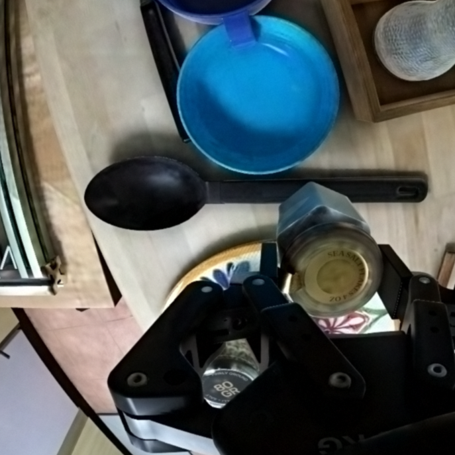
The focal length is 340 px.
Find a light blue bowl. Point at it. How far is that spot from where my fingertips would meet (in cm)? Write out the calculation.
Where the fingertips would meet: at (323, 258), depth ≈ 17.2 cm
Light blue bowl: at (295, 108), depth ≈ 26.7 cm
Ahead = object depth − fingertip depth = 26.7 − 17.2 = 9.5 cm
Right of the fingertips ≈ -0.7 cm
Down from the fingertips ≈ -10.8 cm
Distance = √(ahead² + right² + down²) = √(9.5² + (-0.7)² + (-10.8)²) = 14.4 cm
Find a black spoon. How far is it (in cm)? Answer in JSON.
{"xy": [146, 185], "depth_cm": 28.7}
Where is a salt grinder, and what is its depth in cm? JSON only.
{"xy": [400, 36], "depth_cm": 20.0}
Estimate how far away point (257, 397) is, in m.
0.072
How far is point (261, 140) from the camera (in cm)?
27.5
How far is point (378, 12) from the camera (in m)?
0.236
